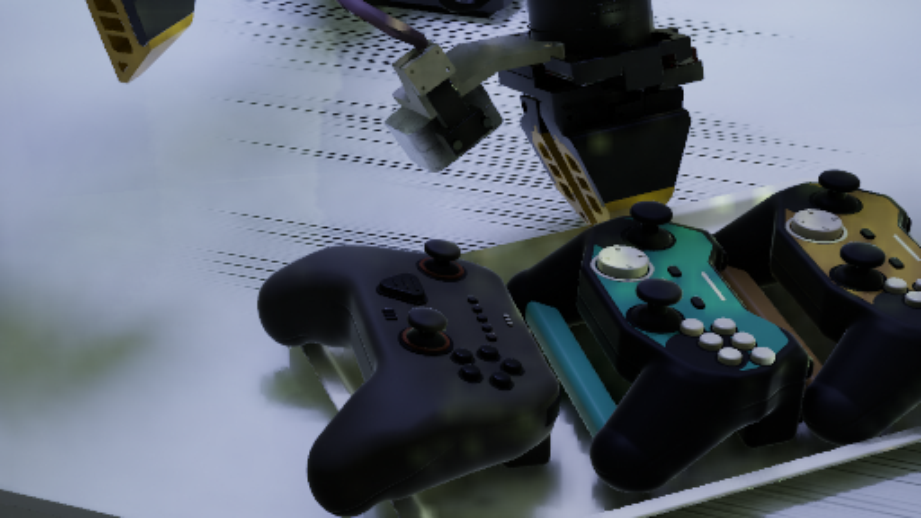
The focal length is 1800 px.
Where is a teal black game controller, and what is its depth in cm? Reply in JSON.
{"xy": [686, 319], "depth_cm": 71.2}
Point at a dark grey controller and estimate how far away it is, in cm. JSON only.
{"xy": [452, 339], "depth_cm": 70.2}
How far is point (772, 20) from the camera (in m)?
1.116
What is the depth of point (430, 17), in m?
1.147
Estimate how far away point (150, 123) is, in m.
1.021
